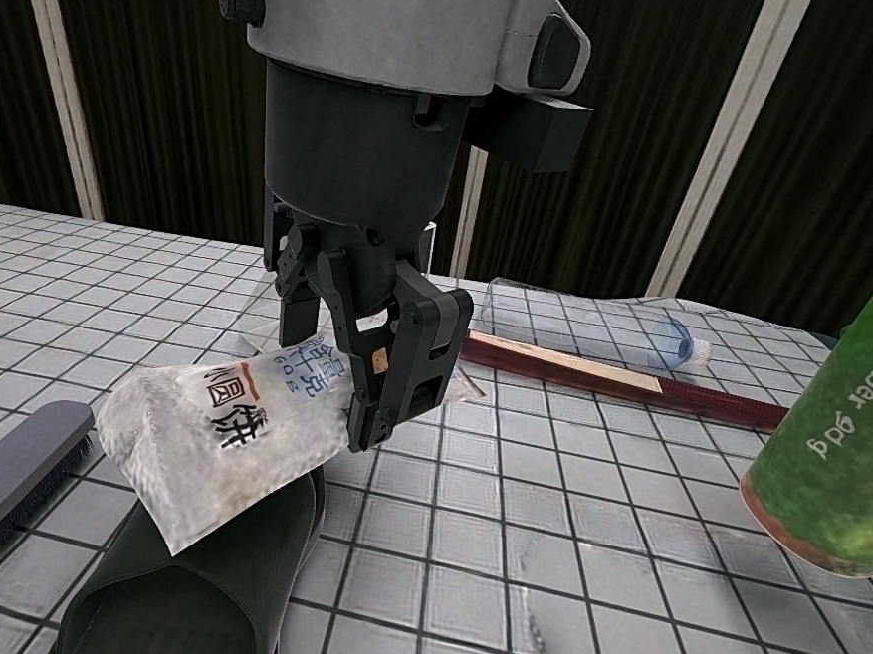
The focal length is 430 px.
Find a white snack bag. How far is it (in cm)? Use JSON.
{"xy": [189, 415], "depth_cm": 18.9}
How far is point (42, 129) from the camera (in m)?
0.98
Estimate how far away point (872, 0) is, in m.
0.60
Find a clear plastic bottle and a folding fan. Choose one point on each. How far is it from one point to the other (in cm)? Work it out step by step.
Clear plastic bottle: at (667, 348), depth: about 43.3 cm
Folding fan: at (514, 355), depth: about 42.9 cm
Gap in the image plane: about 15.5 cm
Depth gap = 43.3 - 42.9 = 0.4 cm
Total distance = sqrt(gap in the image plane^2 + depth gap^2) = sqrt(15.5^2 + 0.4^2) = 15.5 cm
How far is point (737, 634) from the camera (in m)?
0.25
